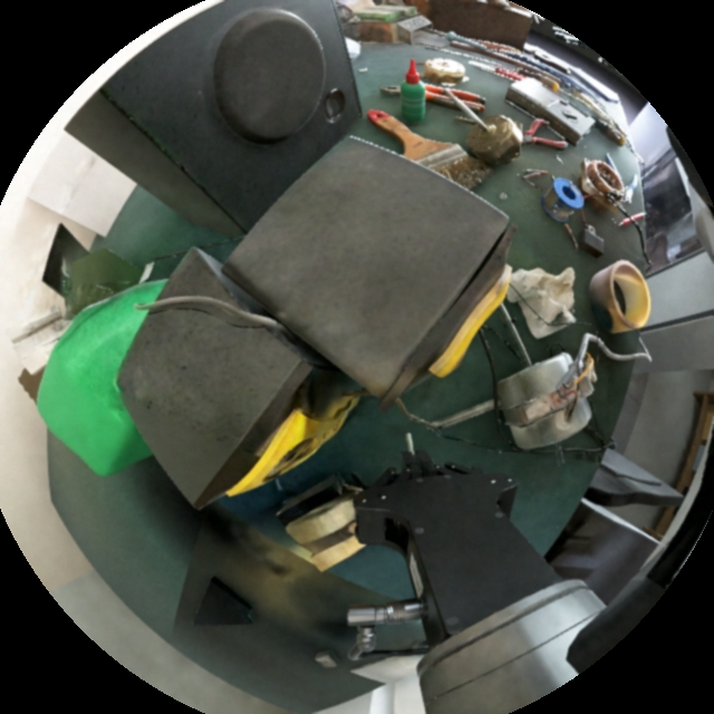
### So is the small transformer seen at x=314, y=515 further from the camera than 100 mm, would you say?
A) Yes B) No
A

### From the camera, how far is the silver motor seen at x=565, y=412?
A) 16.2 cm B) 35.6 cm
A

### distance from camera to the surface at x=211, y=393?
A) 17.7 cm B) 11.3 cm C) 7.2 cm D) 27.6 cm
B

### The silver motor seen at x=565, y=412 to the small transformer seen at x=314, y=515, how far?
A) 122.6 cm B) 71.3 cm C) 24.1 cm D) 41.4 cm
C

